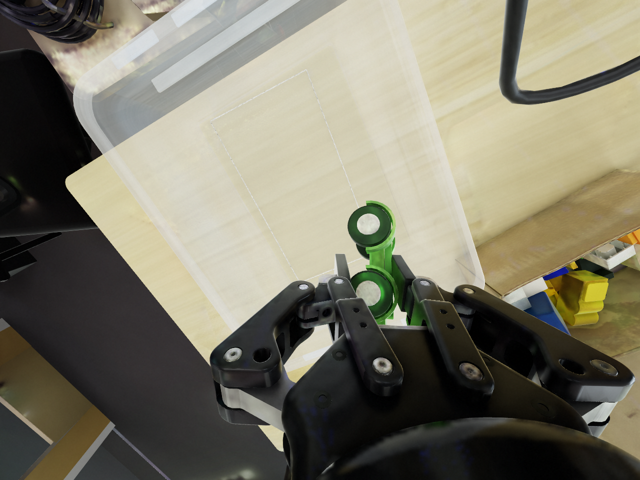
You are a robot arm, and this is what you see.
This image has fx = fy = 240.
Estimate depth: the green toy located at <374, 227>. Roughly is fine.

Roughly 0.16 m.

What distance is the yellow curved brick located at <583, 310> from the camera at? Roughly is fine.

Around 0.32 m.

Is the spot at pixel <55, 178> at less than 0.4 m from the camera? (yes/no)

No

